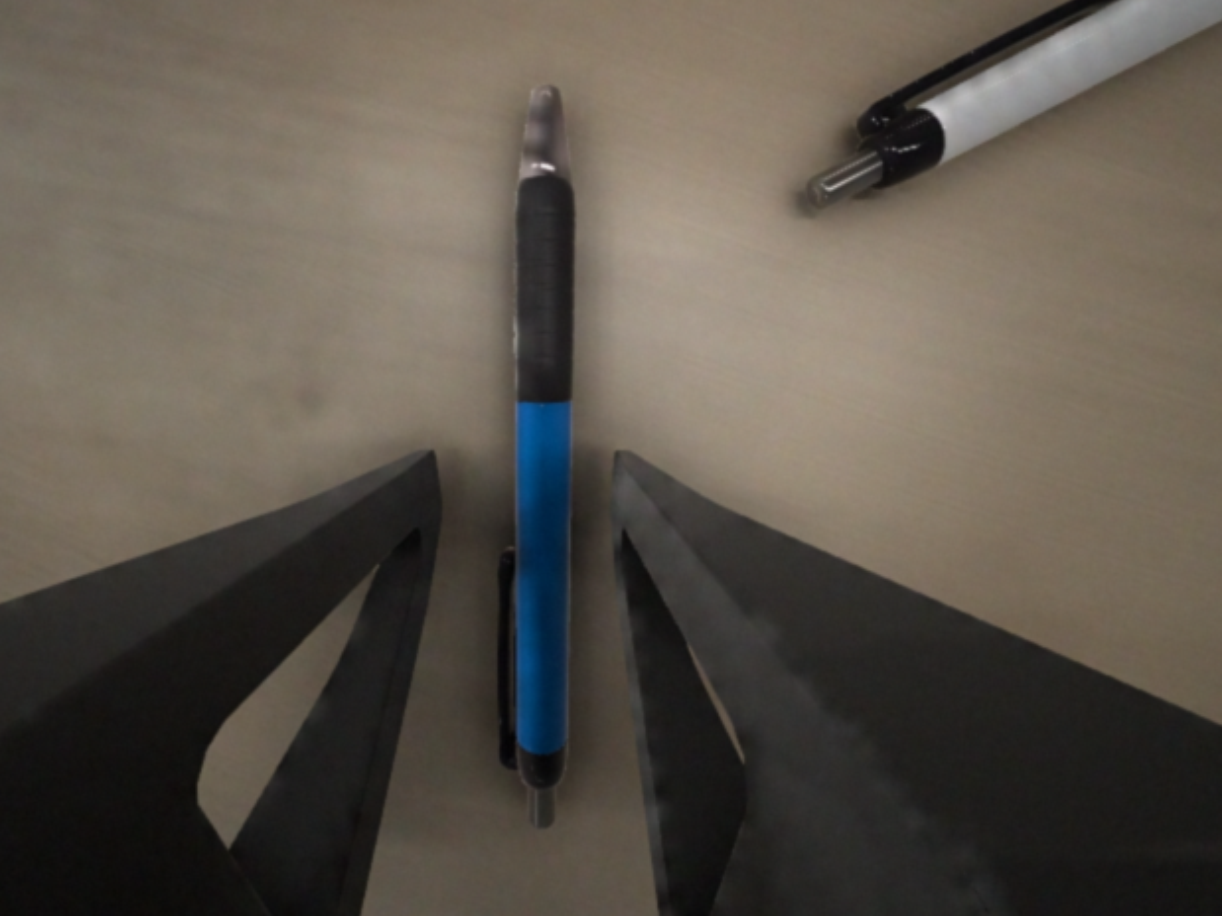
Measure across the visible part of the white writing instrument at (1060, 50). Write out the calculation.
True size ≈ 1.4 cm
Edge pixels: (1042, 13), (1081, 90)
Size in the image = √((1081 - 1042)² + (90 - 13)²) = 86 px
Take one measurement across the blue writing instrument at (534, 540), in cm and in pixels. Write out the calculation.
True size ≈ 12.7 cm
Edge pixels: (530, 823), (540, 176)
Size in the image = √((540 - 530)² + (823 - 176)²) = 647 px
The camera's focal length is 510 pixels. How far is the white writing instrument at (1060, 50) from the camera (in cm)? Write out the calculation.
Depth = focal length × true size / size in the image = 510 × 1.4 / 86 = 8.3 cm
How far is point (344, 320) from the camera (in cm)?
10.0
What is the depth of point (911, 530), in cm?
10.6
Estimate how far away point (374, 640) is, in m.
0.07
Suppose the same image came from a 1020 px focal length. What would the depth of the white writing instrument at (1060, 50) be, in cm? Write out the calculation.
Depth = focal length × true size / size in the image = 1020 × 1.4 / 86 = 16.6 cm
